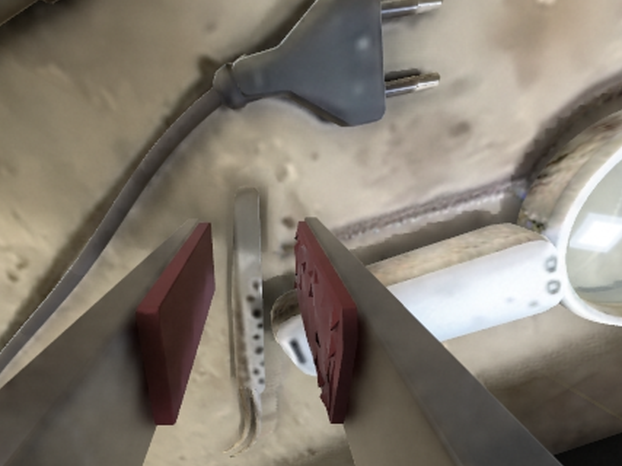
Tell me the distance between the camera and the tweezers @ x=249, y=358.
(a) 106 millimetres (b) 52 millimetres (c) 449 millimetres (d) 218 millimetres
(a) 106 millimetres
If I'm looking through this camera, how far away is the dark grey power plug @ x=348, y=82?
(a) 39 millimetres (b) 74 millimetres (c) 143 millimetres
(b) 74 millimetres
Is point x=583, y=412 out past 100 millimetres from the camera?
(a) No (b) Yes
(b) Yes
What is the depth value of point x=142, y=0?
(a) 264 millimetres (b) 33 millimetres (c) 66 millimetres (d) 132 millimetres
(c) 66 millimetres
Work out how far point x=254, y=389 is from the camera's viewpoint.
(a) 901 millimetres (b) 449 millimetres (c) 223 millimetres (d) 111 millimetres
(d) 111 millimetres
